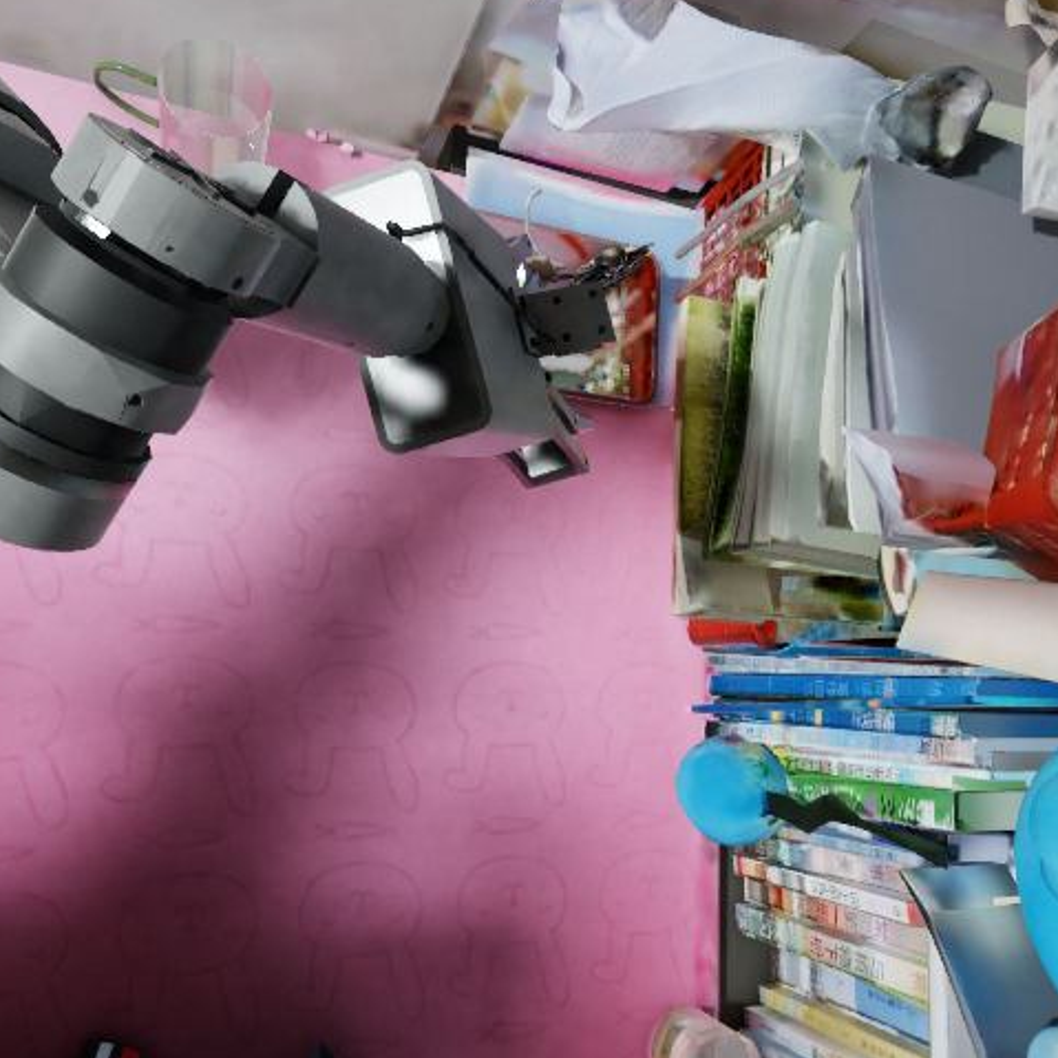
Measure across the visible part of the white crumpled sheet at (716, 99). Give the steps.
True size ≈ 19.6 cm
Opposite edges: (559, 28), (856, 162)
Size in the image = √((856 − 559)² + (162 − 28)²) = 326 px
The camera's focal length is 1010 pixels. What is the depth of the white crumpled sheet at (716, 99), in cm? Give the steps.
Distance = focal length × true size / size in the image = 1010 × 19.6 / 326 = 60.7 cm
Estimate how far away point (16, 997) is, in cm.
55.6
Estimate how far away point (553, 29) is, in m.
0.607
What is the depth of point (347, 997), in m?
0.626
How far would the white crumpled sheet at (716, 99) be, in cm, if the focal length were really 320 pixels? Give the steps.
Distance = focal length × true size / size in the image = 320 × 19.6 / 326 = 19.2 cm
